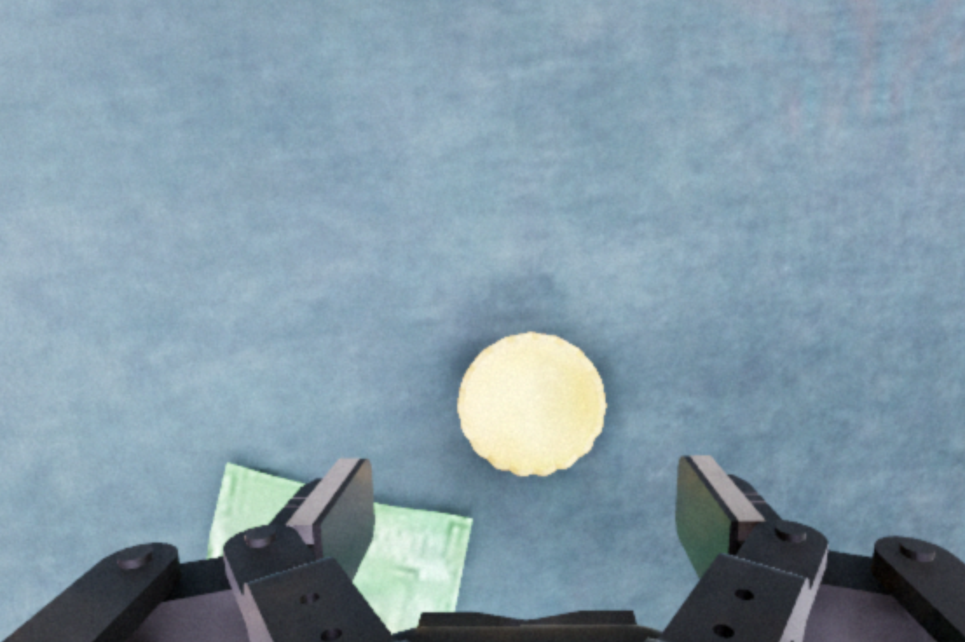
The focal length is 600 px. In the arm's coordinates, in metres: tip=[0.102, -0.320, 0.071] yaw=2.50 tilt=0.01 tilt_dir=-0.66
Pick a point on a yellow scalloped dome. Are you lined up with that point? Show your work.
Yellow scalloped dome: at (559, 398)
Where the gripper would land: (525, 418)
Offset right in the image ≈ 0.012 m
Offset up in the image ≈ 0.008 m
Image right, in the arm's axes = (cos(yaw), sin(yaw)) = (cos(2.50), sin(2.50)) = (-0.801, 0.598)
Image up, in the arm's axes = (-sin(yaw), cos(yaw)) = (-0.598, -0.801)
Move = offset right × image right + offset up × image up = 0.012 × (-0.801, 0.598) + 0.008 × (-0.598, -0.801) = (-0.014, 0.001) m
Target = tip + move = (0.102, -0.320) + (-0.014, 0.001) = (0.088, -0.319) m
Distance to move = √((-0.014)² + 0.001²) = 0.014 m
Lined up (within 0.02 m)? 0.014 < 0.02, so yes
